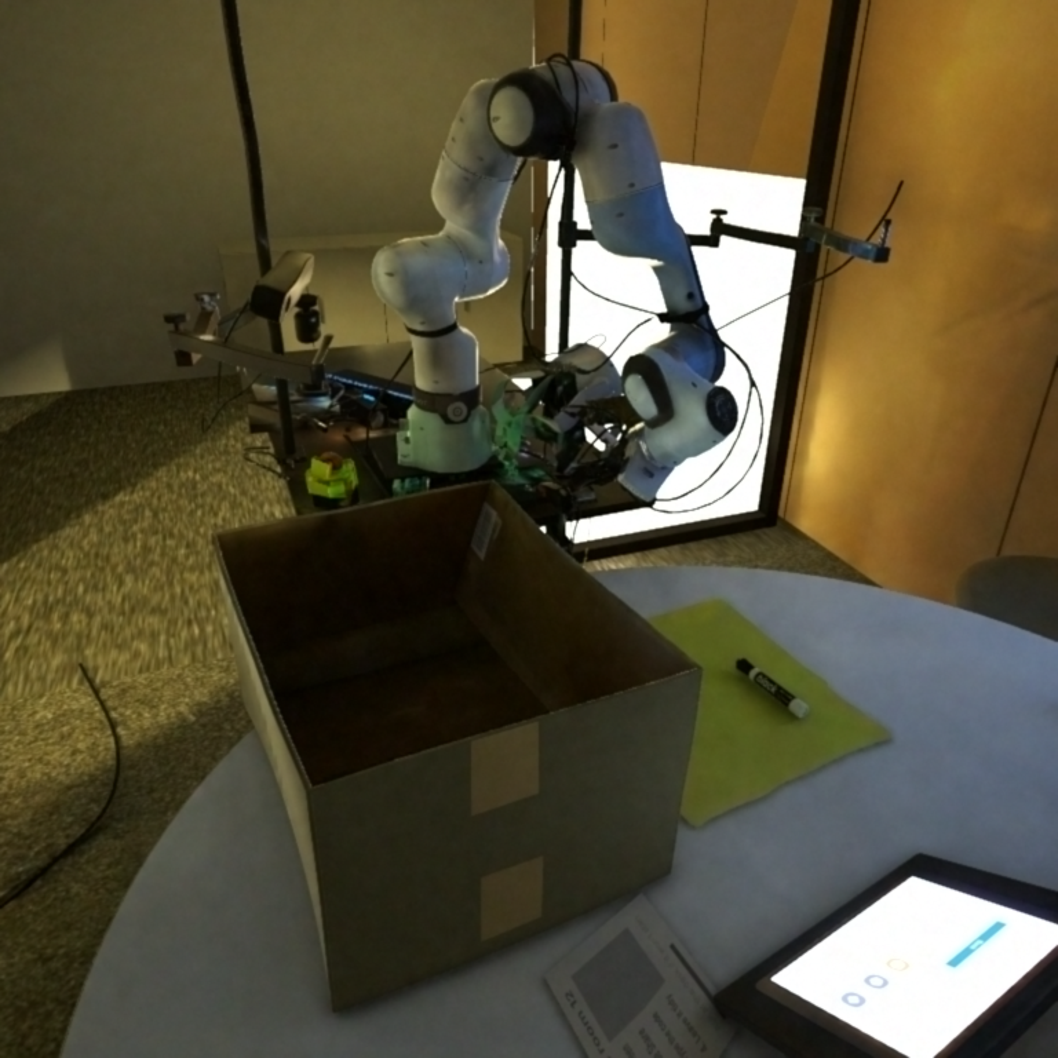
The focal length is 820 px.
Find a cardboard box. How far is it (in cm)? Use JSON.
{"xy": [503, 768], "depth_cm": 67.7}
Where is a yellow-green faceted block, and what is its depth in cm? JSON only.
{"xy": [321, 478], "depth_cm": 136.8}
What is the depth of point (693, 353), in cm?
120.1
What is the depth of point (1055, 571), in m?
1.840
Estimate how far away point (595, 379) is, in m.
1.402
